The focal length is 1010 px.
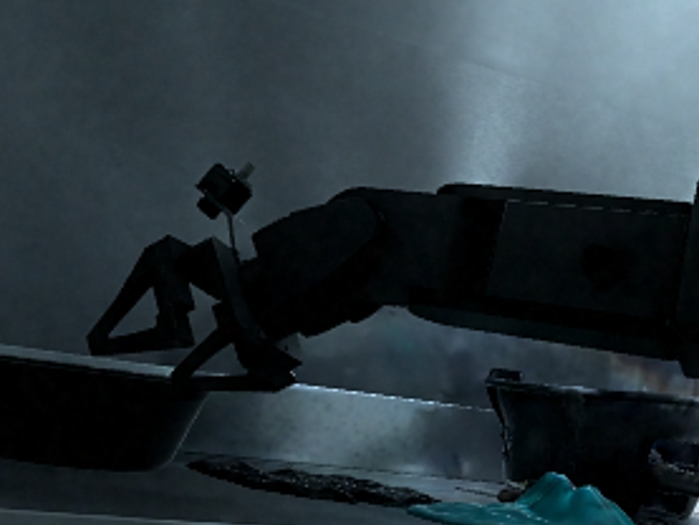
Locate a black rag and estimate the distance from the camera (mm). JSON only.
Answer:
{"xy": [314, 485], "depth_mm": 1062}

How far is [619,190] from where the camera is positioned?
1795 mm

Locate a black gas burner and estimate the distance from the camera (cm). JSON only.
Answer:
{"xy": [571, 427], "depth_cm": 135.3}

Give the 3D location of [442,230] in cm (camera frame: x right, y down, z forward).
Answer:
(5.3, -1.7, 58.9)

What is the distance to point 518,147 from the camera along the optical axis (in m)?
1.695

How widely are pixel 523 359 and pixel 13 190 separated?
85.9 cm

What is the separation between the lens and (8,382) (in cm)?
95.3

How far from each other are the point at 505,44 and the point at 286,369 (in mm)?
1132

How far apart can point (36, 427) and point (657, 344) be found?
2.109 feet

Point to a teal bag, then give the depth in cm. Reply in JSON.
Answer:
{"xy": [566, 518], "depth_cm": 97.5}

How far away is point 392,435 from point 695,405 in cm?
42.5

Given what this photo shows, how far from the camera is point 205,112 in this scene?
1.433 meters

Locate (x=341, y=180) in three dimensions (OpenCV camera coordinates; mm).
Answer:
(-14, -121, 1533)

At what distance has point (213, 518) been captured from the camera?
0.774 m

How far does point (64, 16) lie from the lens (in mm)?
1343

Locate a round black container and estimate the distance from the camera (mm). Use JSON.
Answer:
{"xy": [140, 422], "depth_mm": 1000}

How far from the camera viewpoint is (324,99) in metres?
1.526

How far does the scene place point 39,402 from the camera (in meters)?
0.955
